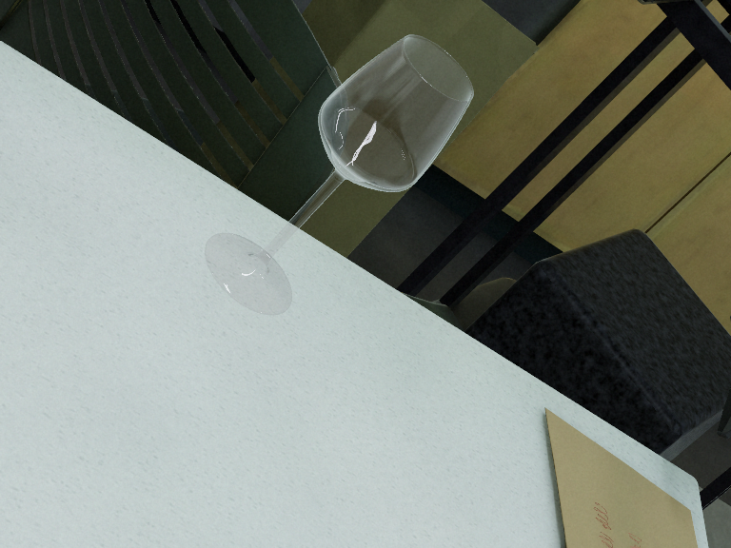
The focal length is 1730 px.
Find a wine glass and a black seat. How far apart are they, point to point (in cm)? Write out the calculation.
Wine glass: pixel (366, 125), depth ≈ 115.6 cm
Black seat: pixel (303, 173), depth ≈ 139.4 cm
Difference across the image ≈ 7.0 cm
Depth difference = 139.4 − 115.6 = 23.8 cm
Straight-line distance = √(difference across the image² + depth difference²) = √(7.0² + 23.8²) = 24.8 cm
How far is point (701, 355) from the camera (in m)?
2.75
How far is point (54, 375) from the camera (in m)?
1.06
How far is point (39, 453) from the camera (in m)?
1.01
